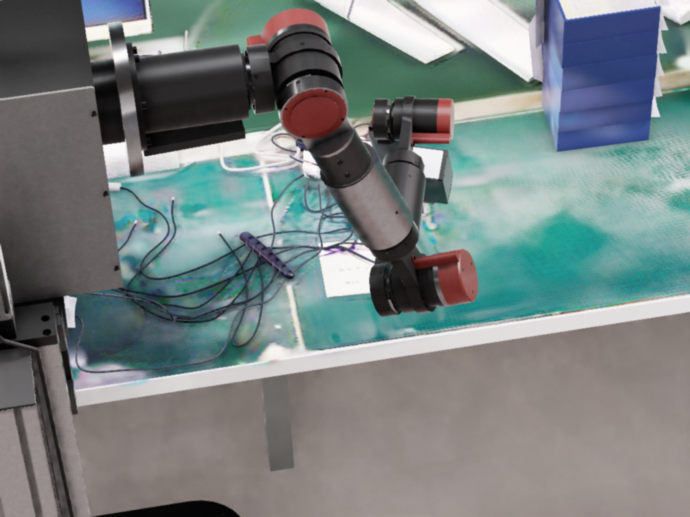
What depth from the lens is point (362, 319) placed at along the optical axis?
296.5cm

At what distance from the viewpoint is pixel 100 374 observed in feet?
9.554

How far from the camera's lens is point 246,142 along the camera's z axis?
3.213m

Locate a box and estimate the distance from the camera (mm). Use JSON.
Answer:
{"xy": [610, 95], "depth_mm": 3104}

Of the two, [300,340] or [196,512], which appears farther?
[196,512]

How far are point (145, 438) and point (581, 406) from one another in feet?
2.427

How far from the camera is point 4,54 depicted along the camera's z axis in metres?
2.309

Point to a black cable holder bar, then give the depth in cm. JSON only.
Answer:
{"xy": [242, 235], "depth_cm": 306.2}

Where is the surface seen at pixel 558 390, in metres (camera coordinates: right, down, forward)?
(0.365, 0.225, 3.818)

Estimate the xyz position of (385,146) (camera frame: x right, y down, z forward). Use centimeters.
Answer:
(5.2, -14.2, 282.7)

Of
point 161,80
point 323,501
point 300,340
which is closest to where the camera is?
point 161,80

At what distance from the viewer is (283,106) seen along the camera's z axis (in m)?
2.355

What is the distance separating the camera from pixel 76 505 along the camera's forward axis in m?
2.540

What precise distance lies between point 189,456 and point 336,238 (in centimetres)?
80.2

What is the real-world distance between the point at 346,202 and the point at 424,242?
0.624 metres

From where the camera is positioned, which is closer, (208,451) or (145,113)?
(145,113)

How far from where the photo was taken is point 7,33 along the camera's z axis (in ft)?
7.655

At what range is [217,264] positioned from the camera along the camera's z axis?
119.83 inches

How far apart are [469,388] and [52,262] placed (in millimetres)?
1504
